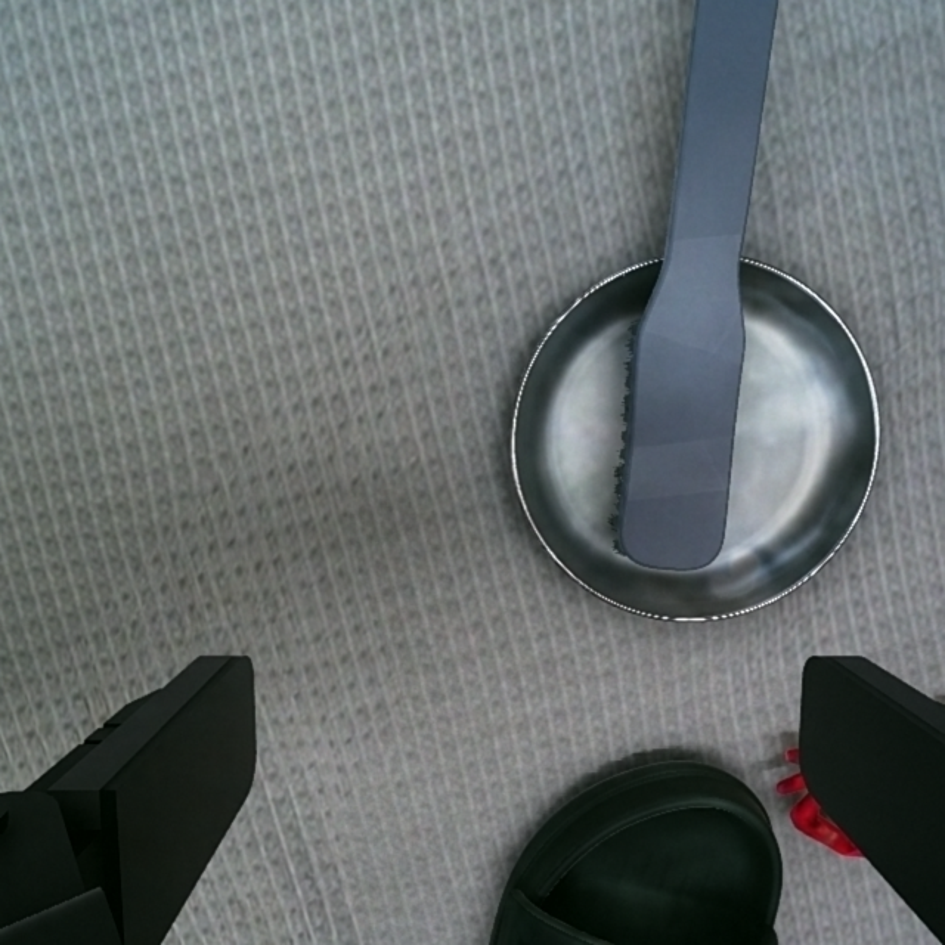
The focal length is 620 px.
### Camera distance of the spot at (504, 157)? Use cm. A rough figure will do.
24 cm

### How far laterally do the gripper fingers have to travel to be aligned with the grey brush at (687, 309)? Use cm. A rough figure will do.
right 7 cm

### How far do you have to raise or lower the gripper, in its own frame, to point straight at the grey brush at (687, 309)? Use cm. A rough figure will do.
up 8 cm

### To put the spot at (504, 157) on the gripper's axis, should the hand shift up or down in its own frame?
up

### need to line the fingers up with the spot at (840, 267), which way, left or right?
right

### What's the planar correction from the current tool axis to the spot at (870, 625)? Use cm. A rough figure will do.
right 16 cm, down 4 cm

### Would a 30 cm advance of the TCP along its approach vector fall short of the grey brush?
no

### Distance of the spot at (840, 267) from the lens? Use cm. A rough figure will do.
25 cm

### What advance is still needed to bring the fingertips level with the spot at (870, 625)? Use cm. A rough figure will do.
15 cm

